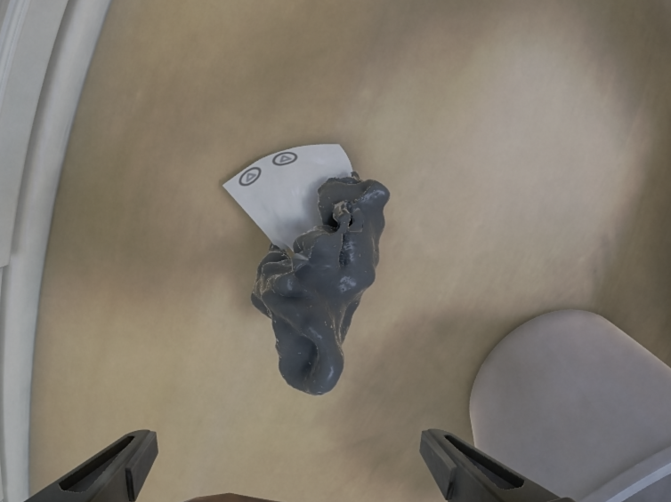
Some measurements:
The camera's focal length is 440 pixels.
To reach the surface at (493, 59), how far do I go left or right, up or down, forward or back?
178 mm right, 223 mm up, 192 mm forward
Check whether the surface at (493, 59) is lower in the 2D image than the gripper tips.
no
